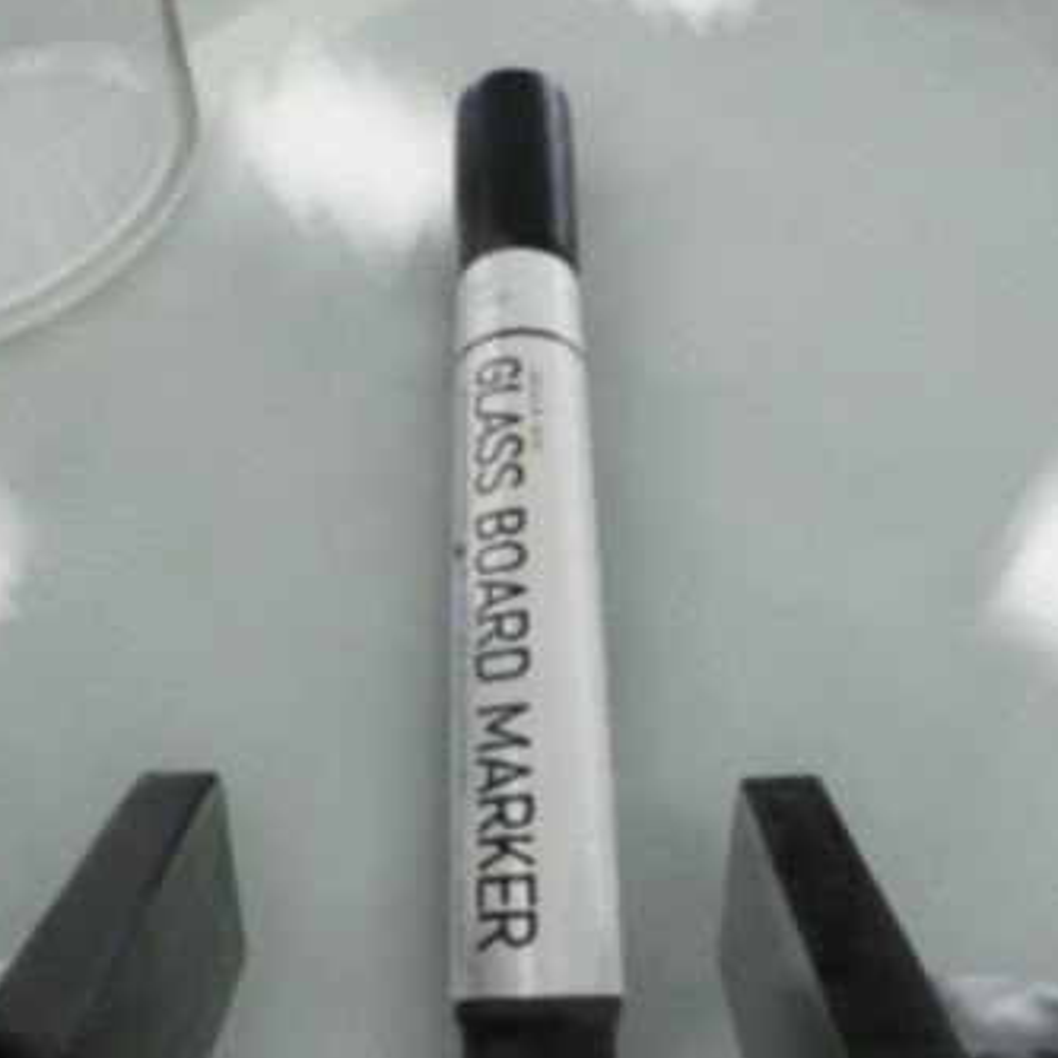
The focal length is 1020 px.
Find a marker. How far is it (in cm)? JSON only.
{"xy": [541, 942], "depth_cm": 7.9}
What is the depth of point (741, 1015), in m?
0.073
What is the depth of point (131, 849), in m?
0.067
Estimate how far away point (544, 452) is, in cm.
10.8
